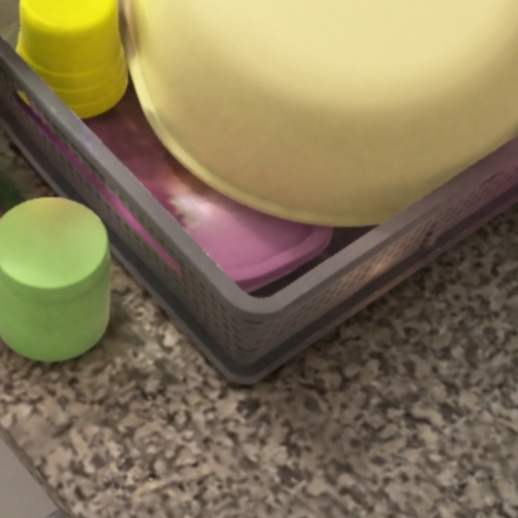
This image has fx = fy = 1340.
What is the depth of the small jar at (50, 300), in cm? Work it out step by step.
Real size: about 10.6 cm
Edges: (50, 197), (50, 361)
Apparent size = 361 - 197 = 164 px
Depth = focal length * real size / apparent size = 1340 * 10.6 / 164 = 86.6 cm
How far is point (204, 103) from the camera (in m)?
0.828
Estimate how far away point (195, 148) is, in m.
0.873
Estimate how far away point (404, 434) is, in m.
0.864
